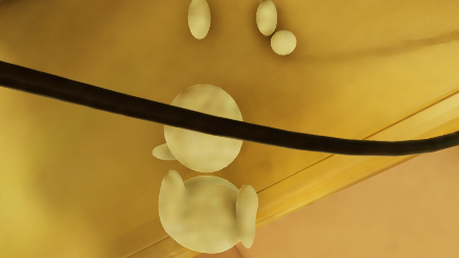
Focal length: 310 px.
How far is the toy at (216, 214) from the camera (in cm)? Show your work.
Real size ~ 4.6 cm
Endpoints: (158, 207), (255, 220)
Apparent size = sqrt((255 - 158)**2 + (220 - 207)**2) = 98 px
Depth = focal length * real size / apparent size = 310 * 4.6 / 98 = 14.6 cm
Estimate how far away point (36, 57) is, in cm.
28.2
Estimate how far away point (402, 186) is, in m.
0.319
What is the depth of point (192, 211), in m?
0.148
